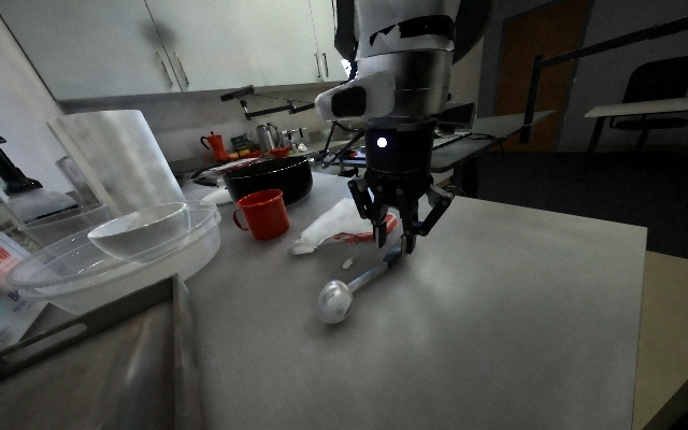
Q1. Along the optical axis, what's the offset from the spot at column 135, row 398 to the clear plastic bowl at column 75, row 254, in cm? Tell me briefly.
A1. Around 18.7 cm deeper.

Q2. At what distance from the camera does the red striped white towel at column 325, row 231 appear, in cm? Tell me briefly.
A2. Approximately 38.2 cm.

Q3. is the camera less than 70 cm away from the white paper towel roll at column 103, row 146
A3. yes

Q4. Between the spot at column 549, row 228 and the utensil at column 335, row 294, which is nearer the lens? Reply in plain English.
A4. The utensil at column 335, row 294, by the look of it.

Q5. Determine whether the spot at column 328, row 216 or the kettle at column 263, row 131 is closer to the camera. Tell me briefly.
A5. Going with the spot at column 328, row 216.

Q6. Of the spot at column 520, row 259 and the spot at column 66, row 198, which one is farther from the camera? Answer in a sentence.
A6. The spot at column 66, row 198 is deeper.

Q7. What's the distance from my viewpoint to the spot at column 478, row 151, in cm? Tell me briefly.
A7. 63.3 cm, roughly.

